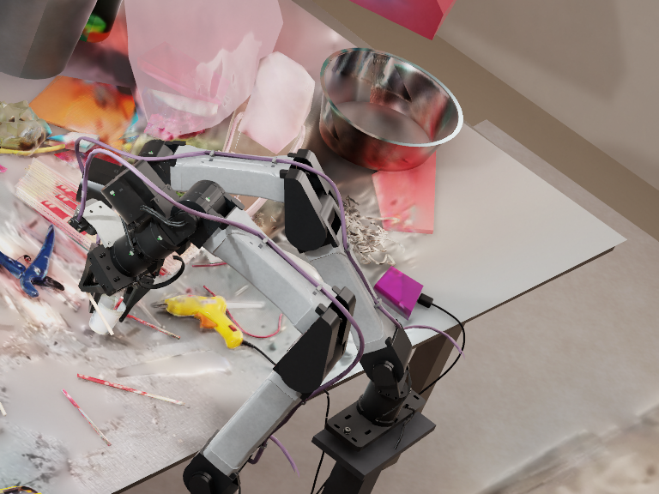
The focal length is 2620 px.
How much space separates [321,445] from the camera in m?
4.033

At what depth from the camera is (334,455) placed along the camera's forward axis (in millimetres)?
4025

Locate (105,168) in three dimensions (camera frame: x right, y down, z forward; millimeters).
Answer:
(-338, -119, 3962)

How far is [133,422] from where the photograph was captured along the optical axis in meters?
3.935

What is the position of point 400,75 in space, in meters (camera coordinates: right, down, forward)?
(0.132, -0.319, 4.883)

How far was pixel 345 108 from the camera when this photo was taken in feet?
15.877

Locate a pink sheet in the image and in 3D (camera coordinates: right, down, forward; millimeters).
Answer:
(395, 196), at (117, -89, 4656)

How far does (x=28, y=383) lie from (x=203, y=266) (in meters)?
0.486

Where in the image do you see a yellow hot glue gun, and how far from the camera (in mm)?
(174, 305), 4160 mm

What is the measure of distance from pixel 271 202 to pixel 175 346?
0.491m

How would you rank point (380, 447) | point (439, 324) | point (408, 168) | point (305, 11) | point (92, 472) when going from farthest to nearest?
point (305, 11) > point (408, 168) > point (439, 324) > point (380, 447) > point (92, 472)

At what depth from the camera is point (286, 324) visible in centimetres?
426.0

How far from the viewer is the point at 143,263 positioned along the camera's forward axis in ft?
11.609

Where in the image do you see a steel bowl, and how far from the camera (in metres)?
[377, 104], 4.889 metres

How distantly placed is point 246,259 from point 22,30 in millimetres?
1165

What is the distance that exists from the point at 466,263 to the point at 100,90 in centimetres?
71.0

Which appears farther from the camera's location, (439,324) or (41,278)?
(439,324)

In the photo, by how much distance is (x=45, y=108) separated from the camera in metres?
4.495

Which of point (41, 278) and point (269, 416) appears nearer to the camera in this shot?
point (269, 416)

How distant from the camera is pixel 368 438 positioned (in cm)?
402.6

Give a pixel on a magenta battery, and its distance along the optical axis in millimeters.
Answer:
(402, 289), 4416 millimeters
